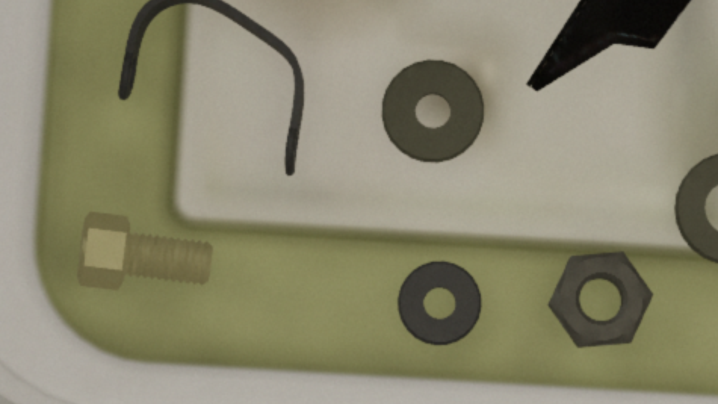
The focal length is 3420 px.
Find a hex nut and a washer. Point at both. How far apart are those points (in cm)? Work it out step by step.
Hex nut: at (567, 286), depth ≈ 52.7 cm
Washer: at (442, 80), depth ≈ 53.1 cm
Difference in the image plane ≈ 3.7 cm
Depth difference = 53.1 - 52.7 = 0.4 cm
Straight-line distance = sqrt(difference in the image plane^2 + depth difference^2) = sqrt(3.7^2 + 0.4^2) = 3.7 cm
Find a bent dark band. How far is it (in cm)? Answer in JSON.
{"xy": [287, 55], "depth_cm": 52.5}
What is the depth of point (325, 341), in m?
0.532
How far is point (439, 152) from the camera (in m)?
0.530
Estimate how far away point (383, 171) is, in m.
0.532
